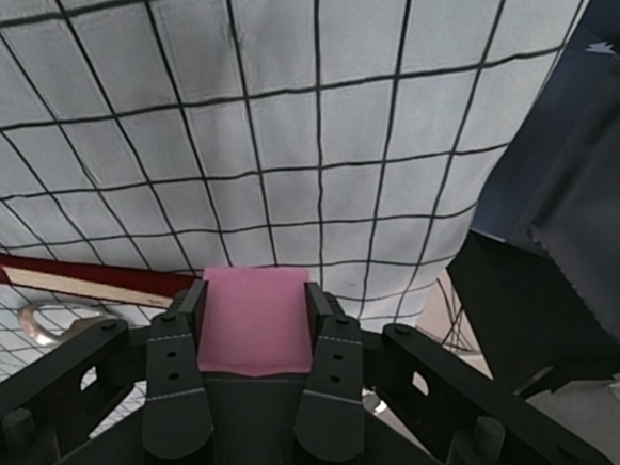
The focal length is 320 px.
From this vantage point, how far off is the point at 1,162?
18 cm
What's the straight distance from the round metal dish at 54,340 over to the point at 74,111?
33 cm
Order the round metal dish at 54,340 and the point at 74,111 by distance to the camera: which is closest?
the point at 74,111
